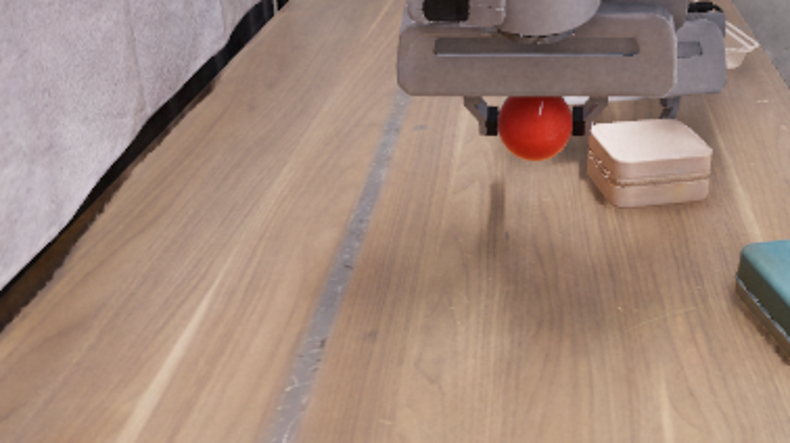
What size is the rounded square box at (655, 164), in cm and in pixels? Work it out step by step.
Real size ≈ 12.0 cm
Endpoints: (587, 164), (710, 164)
Apparent size = 710 - 587 = 123 px
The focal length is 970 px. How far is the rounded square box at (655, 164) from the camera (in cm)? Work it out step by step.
Depth = focal length × real size / apparent size = 970 × 12.0 / 123 = 94.6 cm
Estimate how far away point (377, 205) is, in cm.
91.7
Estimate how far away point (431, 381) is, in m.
0.668
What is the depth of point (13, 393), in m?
0.660
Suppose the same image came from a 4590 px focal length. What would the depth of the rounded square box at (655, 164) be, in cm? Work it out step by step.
Depth = focal length × real size / apparent size = 4590 × 12.0 / 123 = 447.8 cm
